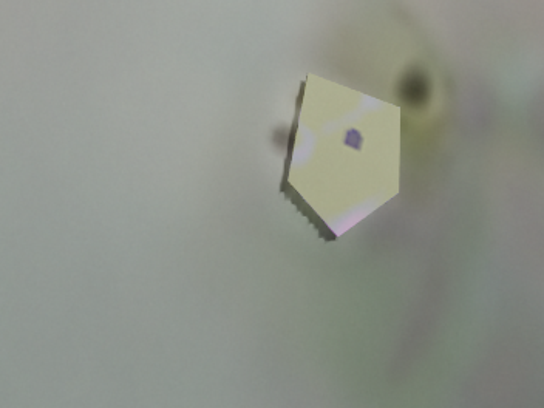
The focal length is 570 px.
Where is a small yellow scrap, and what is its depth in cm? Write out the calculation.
Pixel: (356, 159)
Endpoints: (333, 231), (360, 92)
Apparent size = √((360 − 333)² + (231 − 92)²) = 142 px
Physical size ≈ 2.6 cm
Distance from the camera = focal length × physical size ÷ apparent size = 570 × 2.6 ÷ 142 = 10.4 cm
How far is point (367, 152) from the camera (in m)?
0.10
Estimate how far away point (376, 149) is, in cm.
10.4
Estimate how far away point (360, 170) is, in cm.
10.2
